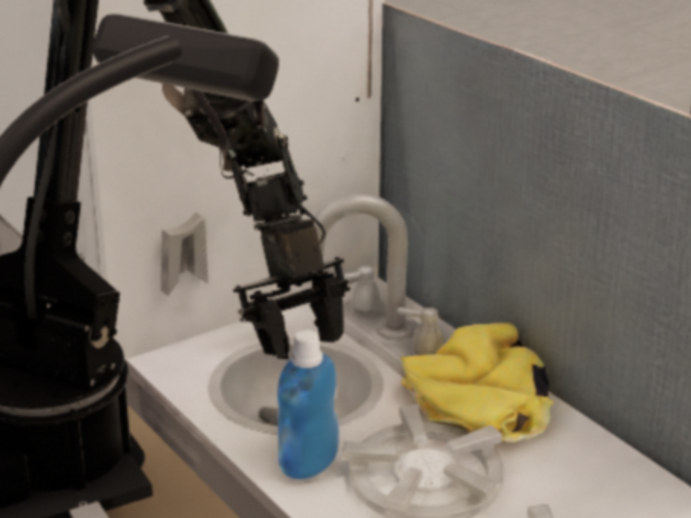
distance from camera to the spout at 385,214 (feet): 4.1
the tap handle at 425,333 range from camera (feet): 4.2
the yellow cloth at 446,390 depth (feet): 3.9
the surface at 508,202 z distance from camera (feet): 4.0
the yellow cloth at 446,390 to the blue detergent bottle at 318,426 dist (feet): 0.5
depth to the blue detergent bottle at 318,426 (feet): 3.7
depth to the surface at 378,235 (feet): 4.7
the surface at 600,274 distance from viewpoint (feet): 3.8
